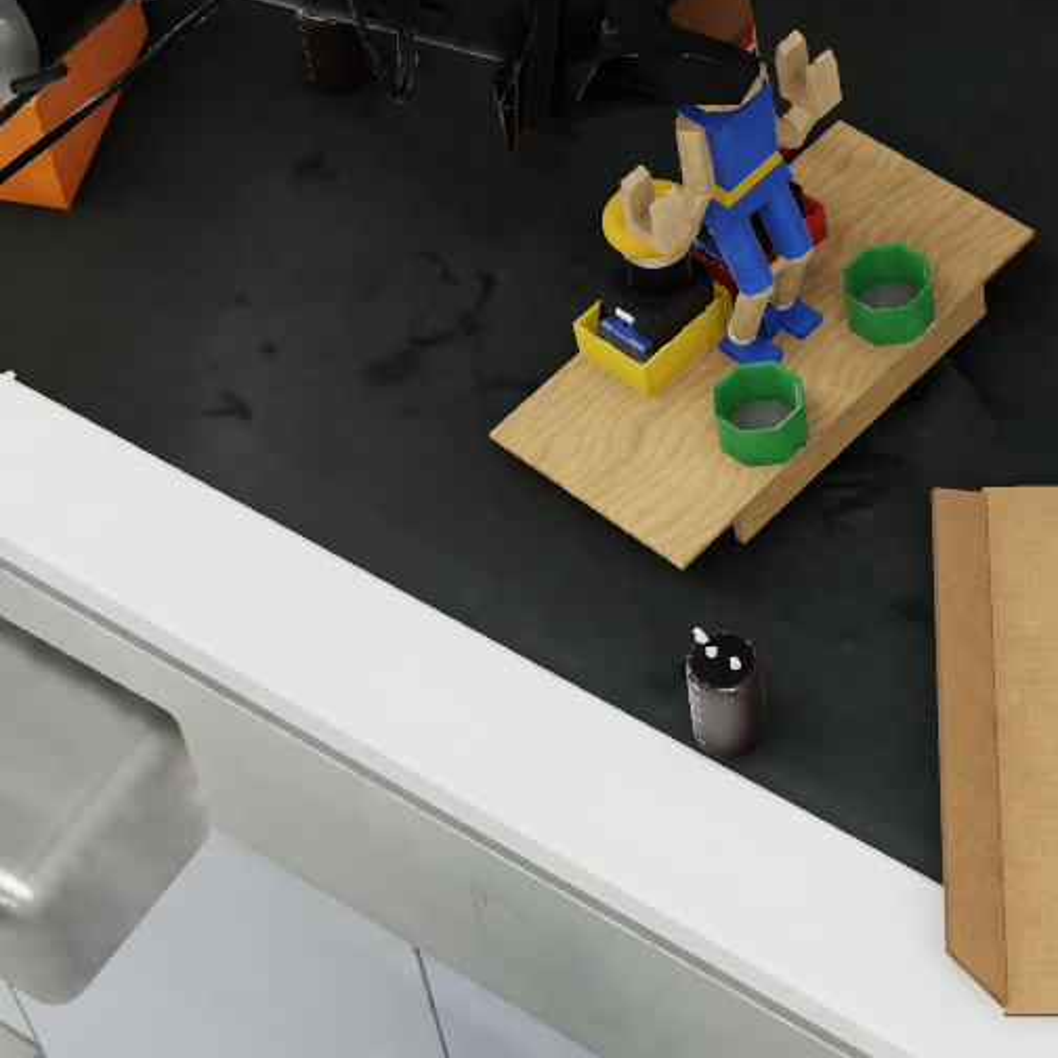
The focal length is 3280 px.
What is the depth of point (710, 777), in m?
1.256
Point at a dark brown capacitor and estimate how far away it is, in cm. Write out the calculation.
Location: (718, 662)
Edges: (688, 695), (763, 689)
Apparent size = sqrt((763 - 688)**2 + (695 - 689)**2) = 75 px
Real size ~ 2.8 cm
Distance from the camera = focal length * real size / apparent size = 3280 * 2.8 / 75 = 122.5 cm
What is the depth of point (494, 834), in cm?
127.0
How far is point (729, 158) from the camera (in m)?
1.246
